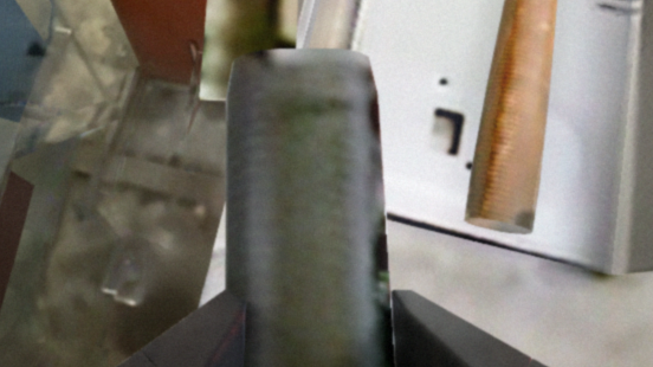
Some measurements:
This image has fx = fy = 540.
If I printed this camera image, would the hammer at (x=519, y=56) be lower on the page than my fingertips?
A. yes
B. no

B. no

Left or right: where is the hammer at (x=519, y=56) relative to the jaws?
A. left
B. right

B. right

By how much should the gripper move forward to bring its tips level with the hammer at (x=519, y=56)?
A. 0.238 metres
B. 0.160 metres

B. 0.160 metres

